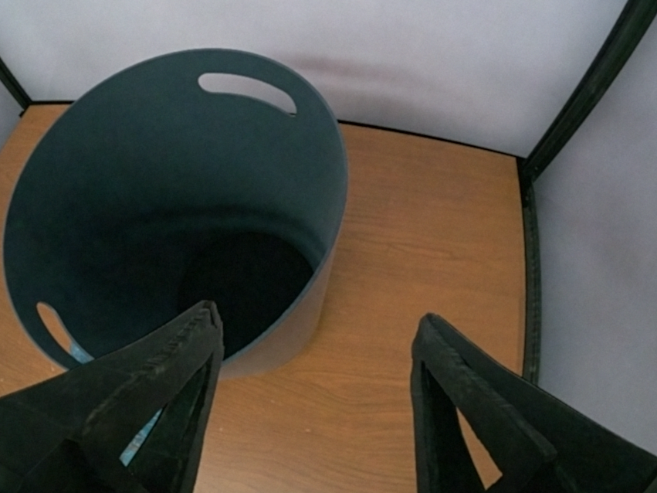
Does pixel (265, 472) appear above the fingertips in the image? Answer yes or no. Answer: No.
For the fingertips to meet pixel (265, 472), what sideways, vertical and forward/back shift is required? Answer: Left: 6.4 cm, down: 34.4 cm, forward: 8.4 cm.
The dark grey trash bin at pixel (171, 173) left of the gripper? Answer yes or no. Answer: Yes.
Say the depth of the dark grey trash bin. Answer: About 32.6 cm.
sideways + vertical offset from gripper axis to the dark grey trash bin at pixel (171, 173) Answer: Left: 15.4 cm, down: 3.3 cm.
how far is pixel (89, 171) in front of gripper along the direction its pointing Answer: About 15.7 cm.
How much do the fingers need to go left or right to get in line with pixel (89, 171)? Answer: Left: 19.6 cm.
